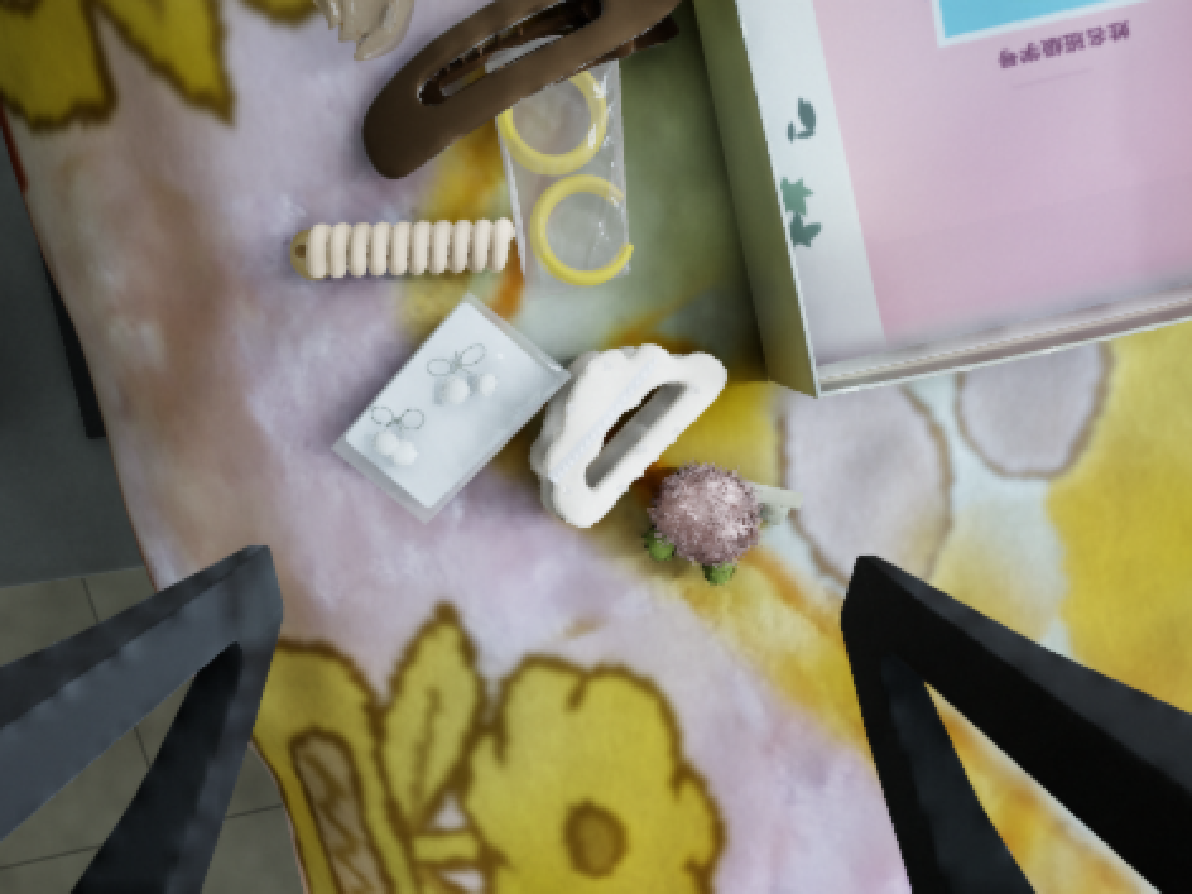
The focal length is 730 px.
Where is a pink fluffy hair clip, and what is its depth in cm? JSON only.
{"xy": [721, 511], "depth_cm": 25.0}
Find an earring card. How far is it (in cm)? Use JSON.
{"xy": [483, 392], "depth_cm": 24.5}
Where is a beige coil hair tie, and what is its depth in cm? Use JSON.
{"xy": [433, 251], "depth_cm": 23.8}
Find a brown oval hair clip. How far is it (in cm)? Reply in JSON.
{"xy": [428, 127], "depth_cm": 22.9}
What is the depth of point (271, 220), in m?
0.25
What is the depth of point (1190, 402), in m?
0.28
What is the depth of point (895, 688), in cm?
10.1
